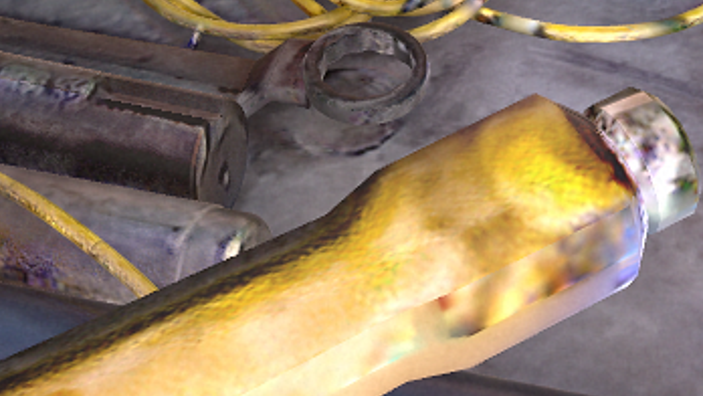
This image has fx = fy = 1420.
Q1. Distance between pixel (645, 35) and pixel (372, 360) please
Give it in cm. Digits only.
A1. 38.9

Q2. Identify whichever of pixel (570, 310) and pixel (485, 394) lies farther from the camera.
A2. pixel (485, 394)

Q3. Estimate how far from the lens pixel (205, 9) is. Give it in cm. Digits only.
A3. 55.6

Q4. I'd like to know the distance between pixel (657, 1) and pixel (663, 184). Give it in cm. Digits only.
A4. 38.9

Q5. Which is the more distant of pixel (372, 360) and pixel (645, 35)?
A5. pixel (645, 35)

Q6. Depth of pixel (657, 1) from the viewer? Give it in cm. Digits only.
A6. 53.6

